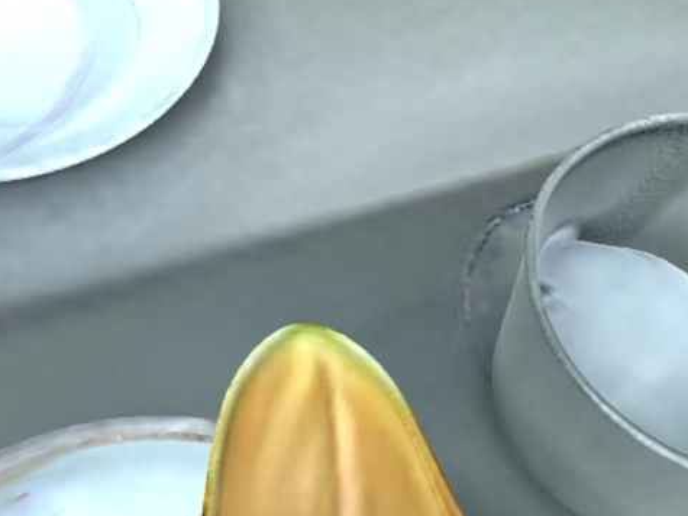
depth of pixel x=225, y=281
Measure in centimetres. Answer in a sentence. The range from the camera to pixel x=225, y=281 is 32.8 cm.
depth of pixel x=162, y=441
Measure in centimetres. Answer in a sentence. The range from the camera to pixel x=162, y=441 is 22.3 cm.
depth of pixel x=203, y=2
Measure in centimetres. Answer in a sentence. The range from the camera to pixel x=203, y=2 is 39.1 cm.
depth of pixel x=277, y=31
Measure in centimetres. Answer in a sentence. The range from the camera to pixel x=277, y=31 is 40.4 cm.
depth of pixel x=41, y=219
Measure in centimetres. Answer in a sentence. The range from the camera to pixel x=41, y=219 is 34.4 cm.
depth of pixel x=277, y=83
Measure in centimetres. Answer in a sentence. The range from the camera to pixel x=277, y=83 is 38.6 cm.
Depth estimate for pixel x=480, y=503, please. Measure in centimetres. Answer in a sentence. The camera sees pixel x=480, y=503 at a depth of 28.2 cm.
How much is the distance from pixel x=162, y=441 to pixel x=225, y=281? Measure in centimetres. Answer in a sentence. The direct distance between pixel x=162, y=441 and pixel x=225, y=281 works out to 11.4 cm.
